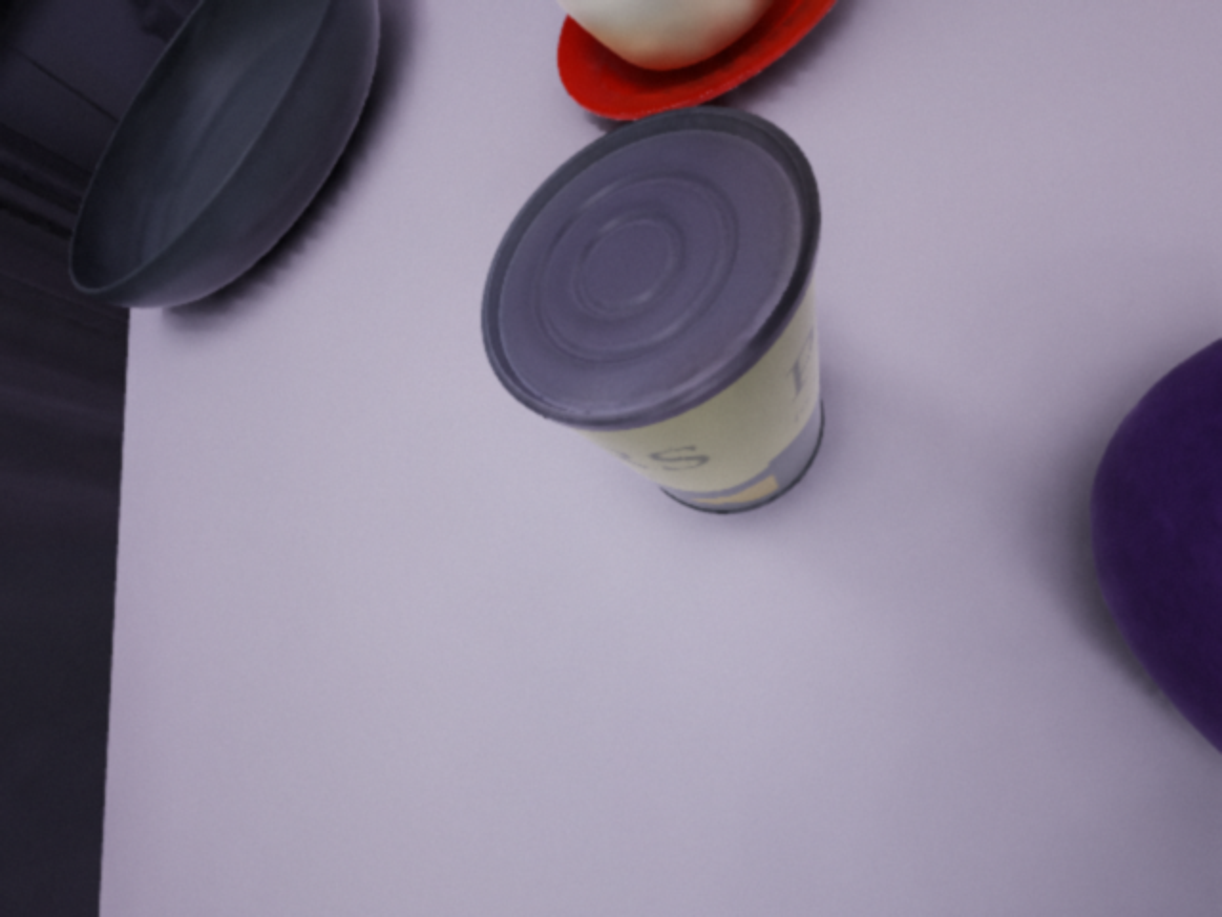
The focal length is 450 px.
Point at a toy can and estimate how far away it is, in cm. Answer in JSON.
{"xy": [655, 276], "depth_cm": 5.3}
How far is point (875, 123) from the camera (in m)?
0.11
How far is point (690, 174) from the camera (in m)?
0.06
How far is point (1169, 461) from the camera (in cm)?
5.0
